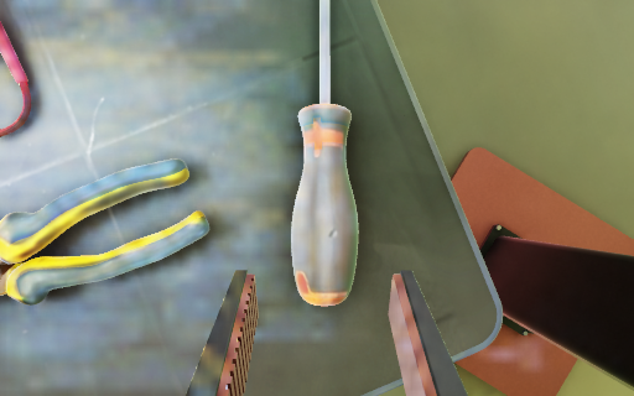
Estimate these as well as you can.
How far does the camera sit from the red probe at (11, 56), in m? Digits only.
0.24
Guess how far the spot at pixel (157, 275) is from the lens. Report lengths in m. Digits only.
0.24
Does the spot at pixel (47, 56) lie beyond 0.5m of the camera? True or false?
False
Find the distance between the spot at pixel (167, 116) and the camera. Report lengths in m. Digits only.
0.24
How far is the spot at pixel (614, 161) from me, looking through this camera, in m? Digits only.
0.97
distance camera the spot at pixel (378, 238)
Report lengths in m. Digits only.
0.24
